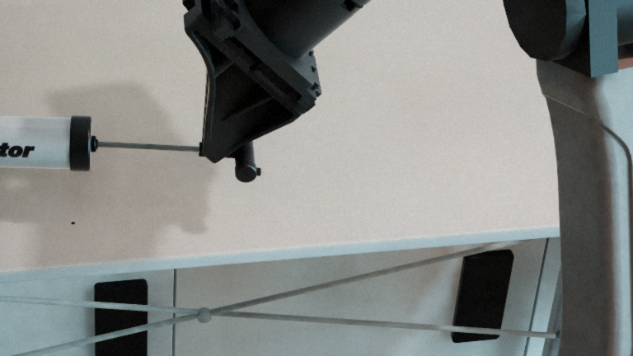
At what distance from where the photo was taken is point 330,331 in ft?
6.08

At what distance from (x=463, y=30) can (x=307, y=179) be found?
24.2cm

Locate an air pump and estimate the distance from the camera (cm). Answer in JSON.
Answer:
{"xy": [56, 136], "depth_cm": 116.2}

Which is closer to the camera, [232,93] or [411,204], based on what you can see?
[232,93]

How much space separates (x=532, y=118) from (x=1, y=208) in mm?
410

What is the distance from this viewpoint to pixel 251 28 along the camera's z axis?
110.0cm

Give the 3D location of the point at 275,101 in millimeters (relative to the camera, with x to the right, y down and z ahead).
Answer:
(-27, -51, 1160)

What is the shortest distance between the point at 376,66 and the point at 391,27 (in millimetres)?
58

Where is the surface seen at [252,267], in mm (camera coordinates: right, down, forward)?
(-65, 90, 1772)

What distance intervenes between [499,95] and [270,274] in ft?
1.59

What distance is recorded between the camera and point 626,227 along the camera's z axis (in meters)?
0.85

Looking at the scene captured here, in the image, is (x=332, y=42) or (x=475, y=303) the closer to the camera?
(x=332, y=42)

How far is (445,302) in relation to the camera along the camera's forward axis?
1.86m

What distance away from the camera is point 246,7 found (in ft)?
3.66

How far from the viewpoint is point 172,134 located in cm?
129.8

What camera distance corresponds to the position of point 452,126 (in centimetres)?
133.0

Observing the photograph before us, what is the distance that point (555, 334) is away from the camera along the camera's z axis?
1.85 metres

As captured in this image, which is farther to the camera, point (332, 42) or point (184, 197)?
point (332, 42)
